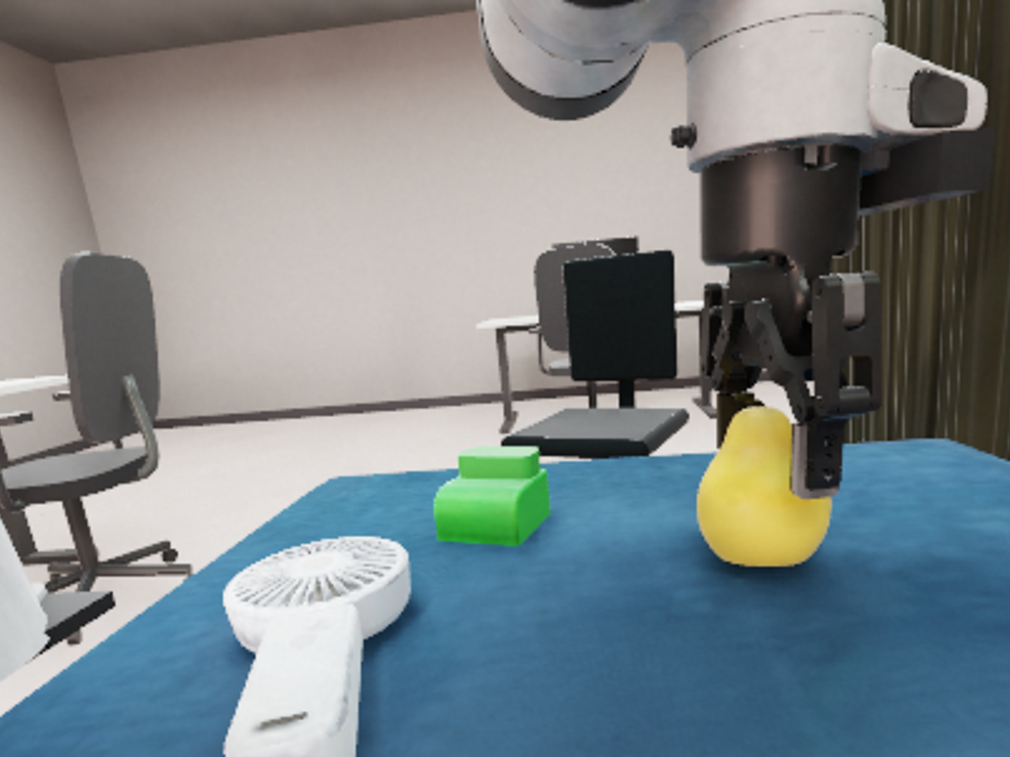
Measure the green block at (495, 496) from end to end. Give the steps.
True span ≈ 8.1 cm
Opposite edges: (436, 496), (548, 496)
Span in the image = 548 - 436 = 112 px
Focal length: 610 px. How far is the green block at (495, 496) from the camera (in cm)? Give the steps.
Depth = focal length × true span / span in the image = 610 × 8.1 / 112 = 44.1 cm
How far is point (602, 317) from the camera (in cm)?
213.7
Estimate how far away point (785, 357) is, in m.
0.290
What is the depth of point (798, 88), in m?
0.258
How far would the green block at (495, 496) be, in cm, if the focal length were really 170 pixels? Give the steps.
Depth = focal length × true span / span in the image = 170 × 8.1 / 112 = 12.3 cm
